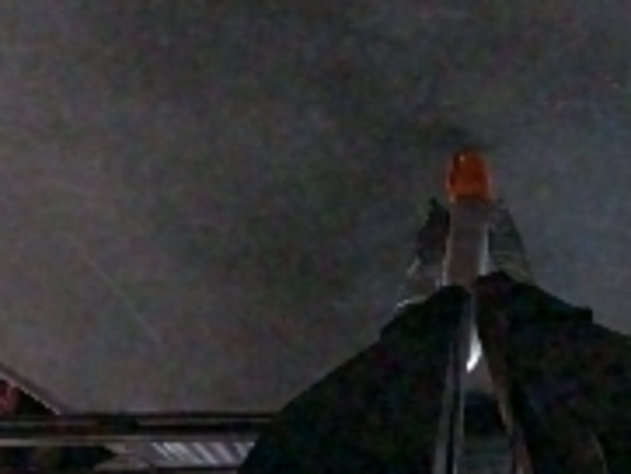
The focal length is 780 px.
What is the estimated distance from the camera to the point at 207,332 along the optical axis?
1.554ft

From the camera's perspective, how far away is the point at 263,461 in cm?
7.9

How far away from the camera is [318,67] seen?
26.8 cm

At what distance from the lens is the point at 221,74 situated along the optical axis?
10.89 inches

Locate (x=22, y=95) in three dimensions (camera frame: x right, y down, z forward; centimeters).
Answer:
(-9.6, -4.7, 29.7)

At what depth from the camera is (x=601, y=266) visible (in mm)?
370

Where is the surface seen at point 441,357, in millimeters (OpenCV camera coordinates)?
(18, 17, 107)

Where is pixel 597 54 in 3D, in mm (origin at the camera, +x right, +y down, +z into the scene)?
(94, -60, 247)

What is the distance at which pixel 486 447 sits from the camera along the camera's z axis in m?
0.527

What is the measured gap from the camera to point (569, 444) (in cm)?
8.4

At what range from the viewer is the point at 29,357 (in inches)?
20.61

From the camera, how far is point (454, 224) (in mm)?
232
